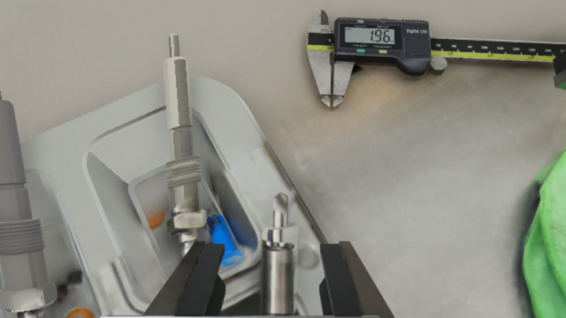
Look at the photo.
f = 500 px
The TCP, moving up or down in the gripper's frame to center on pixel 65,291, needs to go 1.5 inches down.
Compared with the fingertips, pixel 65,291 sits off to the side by 4.3 inches left.
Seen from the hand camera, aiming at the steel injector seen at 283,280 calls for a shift down.
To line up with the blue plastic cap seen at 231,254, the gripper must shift left.
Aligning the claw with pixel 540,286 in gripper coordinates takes 5.3 inches right and 1.3 inches down.
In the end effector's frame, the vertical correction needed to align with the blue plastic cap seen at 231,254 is 0.6 inches down.
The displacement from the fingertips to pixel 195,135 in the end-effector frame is 1.8 inches left, 1.6 inches up and 3.5 inches forward.
